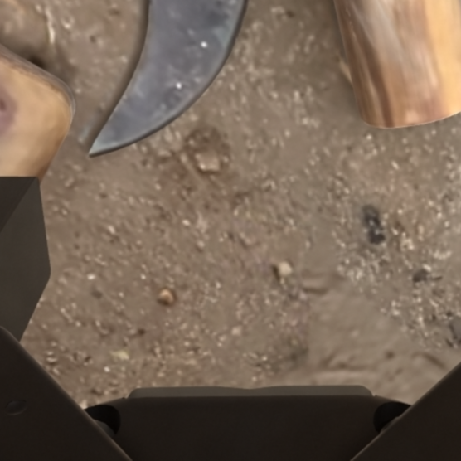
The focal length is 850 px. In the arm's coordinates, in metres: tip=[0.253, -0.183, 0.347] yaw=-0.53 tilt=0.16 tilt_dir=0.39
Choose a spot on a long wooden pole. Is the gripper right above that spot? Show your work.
Long wooden pole: at (386, 2)
Where the gripper would land: (229, 18)
Gap right in the picture ≈ 0.076 m
Gap up in the picture ≈ 0.015 m
Picture right, in the arm's axes = (cos(yaw), sin(yaw)) = (cos(-0.53), sin(-0.53)) = (0.863, -0.506)
Picture up, in the arm's axes = (-sin(yaw), cos(yaw)) = (0.506, 0.863)
Move = gap right × picture right + gap up × picture up = 0.076 × (0.863, -0.506) + 0.015 × (0.506, 0.863) = (0.073, -0.026) m
Goal = tip + move = (0.253, -0.183) + (0.073, -0.026) = (0.326, -0.209) m
Length of the move = √(0.073² + (-0.026)²) = 0.077 m
Lined up (within 0.02 m)? 0.077 ≥ 0.02, so no
